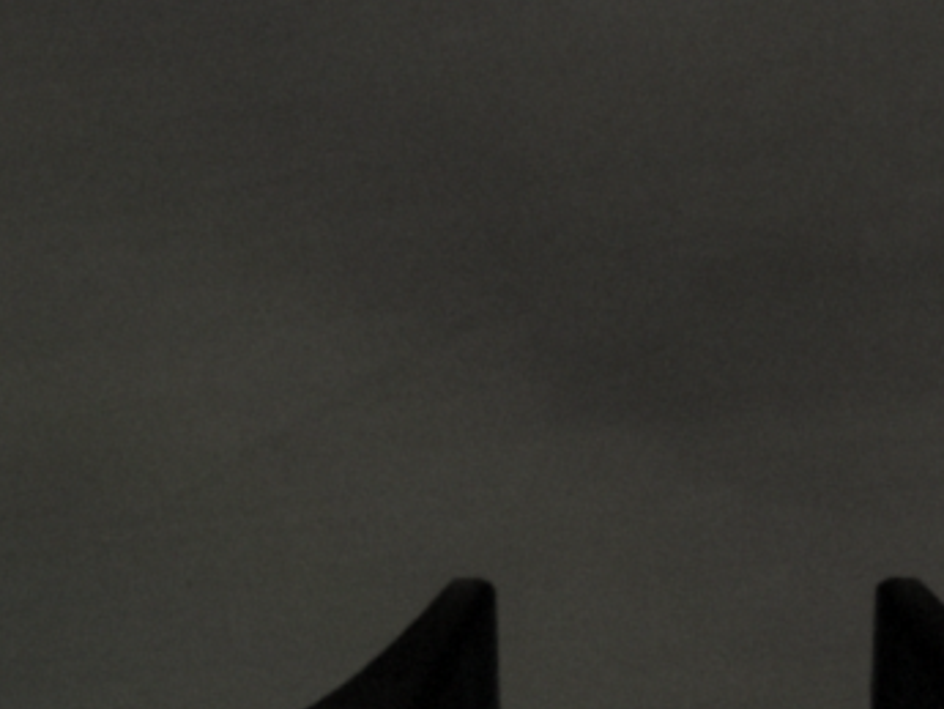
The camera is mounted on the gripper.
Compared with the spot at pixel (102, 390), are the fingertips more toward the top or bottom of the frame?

Bottom.

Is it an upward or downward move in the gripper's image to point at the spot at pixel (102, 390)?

Up.

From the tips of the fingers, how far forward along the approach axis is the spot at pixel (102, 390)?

0.058 m.

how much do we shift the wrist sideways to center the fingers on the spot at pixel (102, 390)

Left by 0.098 m.

